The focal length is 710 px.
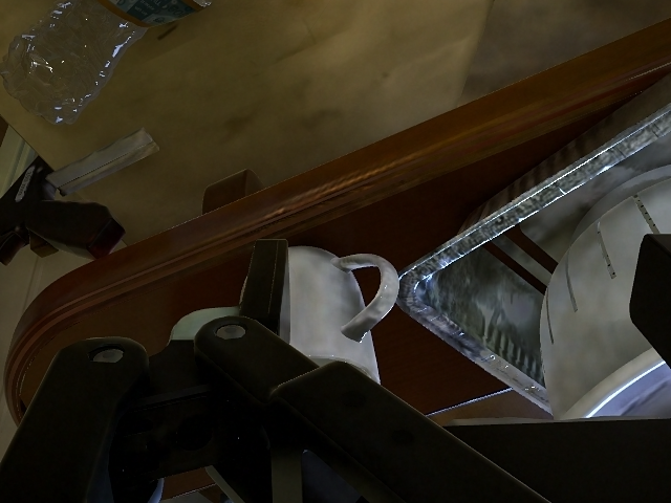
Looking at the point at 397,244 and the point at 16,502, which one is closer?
the point at 16,502

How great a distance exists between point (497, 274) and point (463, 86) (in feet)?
0.565

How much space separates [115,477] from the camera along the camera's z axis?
0.353ft

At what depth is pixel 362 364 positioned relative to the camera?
396 mm

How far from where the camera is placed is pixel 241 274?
477 millimetres

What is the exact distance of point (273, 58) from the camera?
543 mm

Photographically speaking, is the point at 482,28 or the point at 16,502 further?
the point at 482,28

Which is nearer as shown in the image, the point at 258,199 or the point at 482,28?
the point at 258,199

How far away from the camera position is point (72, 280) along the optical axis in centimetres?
50.3

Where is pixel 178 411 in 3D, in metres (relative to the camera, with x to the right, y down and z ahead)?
(-0.024, 0.024, 0.107)

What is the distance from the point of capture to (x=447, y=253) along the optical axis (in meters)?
0.400

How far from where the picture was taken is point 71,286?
0.499 m

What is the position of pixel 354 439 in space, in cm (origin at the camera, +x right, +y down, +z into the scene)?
(0.2, 2.2, 8.3)

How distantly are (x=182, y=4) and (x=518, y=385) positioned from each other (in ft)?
1.116

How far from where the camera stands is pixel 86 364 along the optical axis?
10.4 centimetres

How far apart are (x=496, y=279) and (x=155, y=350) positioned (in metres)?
0.251

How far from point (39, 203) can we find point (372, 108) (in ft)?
0.911
